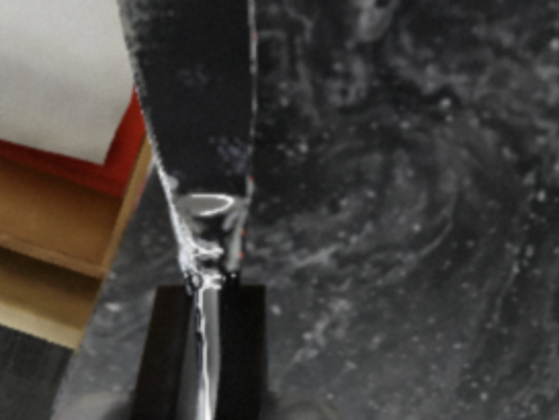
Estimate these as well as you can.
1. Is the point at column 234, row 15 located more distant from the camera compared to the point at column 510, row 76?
no
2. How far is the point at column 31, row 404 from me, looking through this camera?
137.7 centimeters
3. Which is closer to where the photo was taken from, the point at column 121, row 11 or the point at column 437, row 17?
the point at column 121, row 11
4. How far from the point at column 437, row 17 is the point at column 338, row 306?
7.9 centimeters
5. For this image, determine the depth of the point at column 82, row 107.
35.3 centimeters
